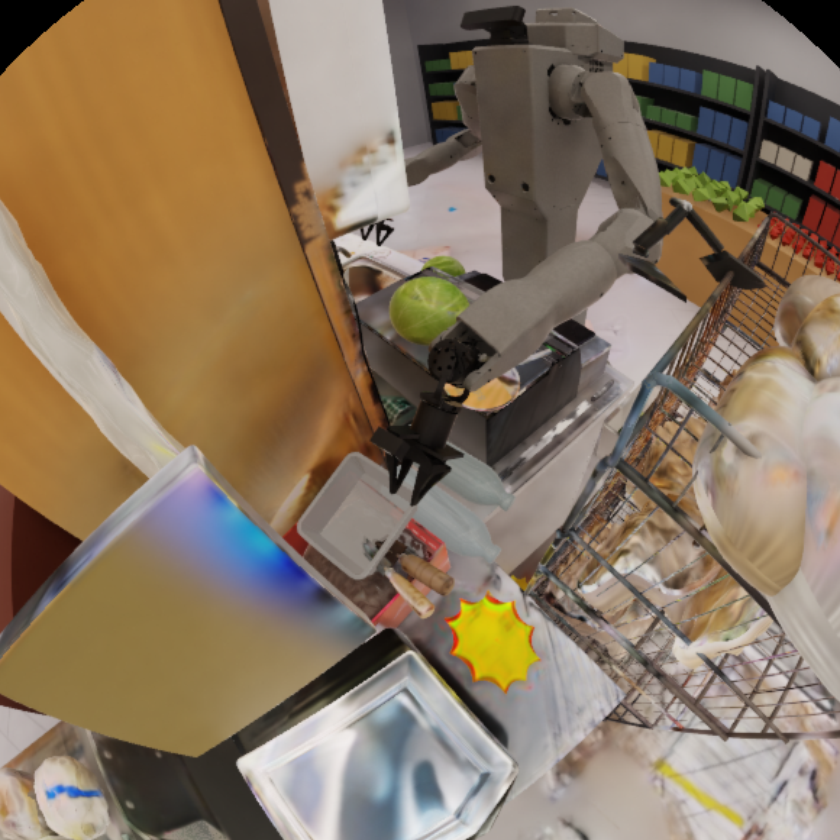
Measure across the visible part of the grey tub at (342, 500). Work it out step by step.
Real size ≈ 15.8 cm
Edge pixels: (320, 489), (395, 541)
Apparent size = √((395 - 320)² + (541 - 489)²) = 91 px
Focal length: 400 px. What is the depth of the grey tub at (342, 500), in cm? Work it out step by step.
Depth = focal length · real size / apparent size = 400 · 15.8 / 91 = 69.5 cm
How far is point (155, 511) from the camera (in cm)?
18.7
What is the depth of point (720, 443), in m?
0.20
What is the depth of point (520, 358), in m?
0.56
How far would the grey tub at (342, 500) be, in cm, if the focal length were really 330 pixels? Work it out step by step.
Depth = focal length · real size / apparent size = 330 · 15.8 / 91 = 57.3 cm
